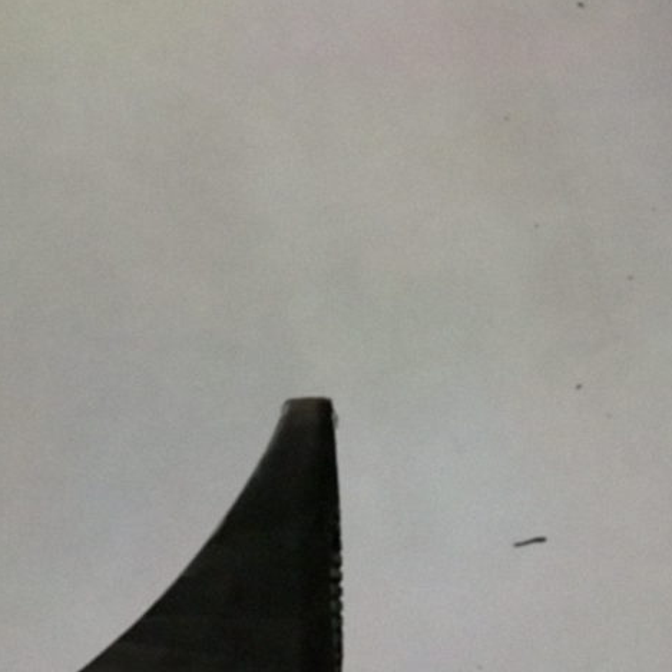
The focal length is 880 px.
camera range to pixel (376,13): 42.7 cm
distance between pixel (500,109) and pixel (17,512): 28.8 cm
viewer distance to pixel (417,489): 39.2 cm
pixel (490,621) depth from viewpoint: 38.4 cm
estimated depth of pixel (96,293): 40.0 cm
